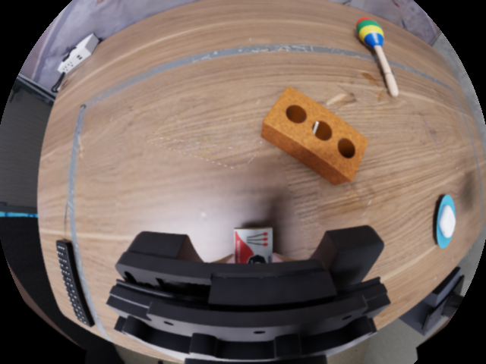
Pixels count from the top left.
Q: Would the brown block at 289,132 remain out ahead of the end effector after it moves 66 mm forward? Reply YES or NO.
A: NO
Q: Tell me the sideways distance I'd have to cover to line up with the brown block at 289,132.
A: right 31 mm
Q: wrist camera vertical offset from the gripper axis to the brown block at 289,132
A: up 107 mm
